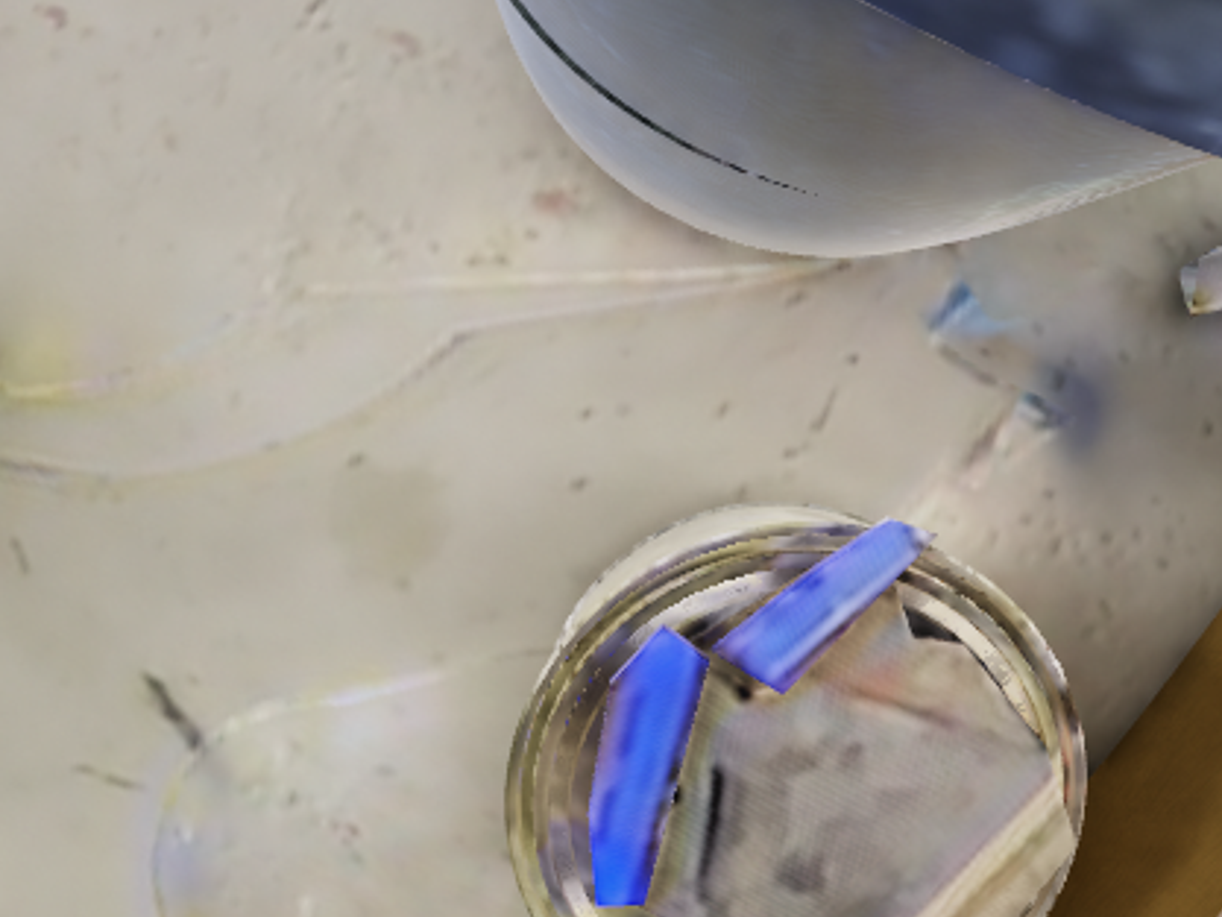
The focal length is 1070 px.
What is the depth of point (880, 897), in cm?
26.3
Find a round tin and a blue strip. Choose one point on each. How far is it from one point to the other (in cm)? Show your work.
Round tin: pixel (701, 552), depth: about 26.3 cm
Blue strip: pixel (622, 842), depth: about 25.0 cm
Gap across the image: about 7.4 cm
Depth gap = 26.3 - 25.0 = 1.3 cm
Total distance = sqrt(gap across the image^2 + depth gap^2) = sqrt(7.4^2 + 1.3^2) = 7.5 cm
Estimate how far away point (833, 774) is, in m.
0.261
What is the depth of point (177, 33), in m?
0.328
